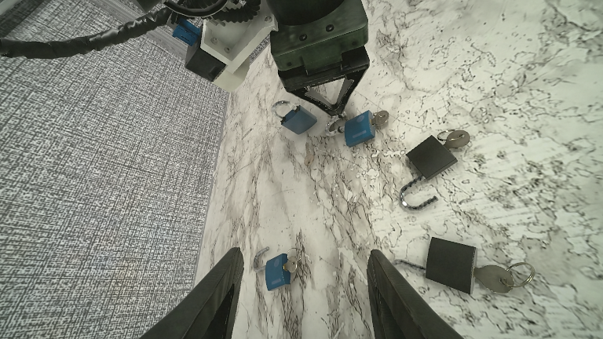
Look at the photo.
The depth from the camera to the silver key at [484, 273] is 15.0cm.
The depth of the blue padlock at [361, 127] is 26.1cm.
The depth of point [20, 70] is 42.9cm.
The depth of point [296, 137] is 37.9cm.
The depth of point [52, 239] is 38.5cm.
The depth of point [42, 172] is 40.4cm.
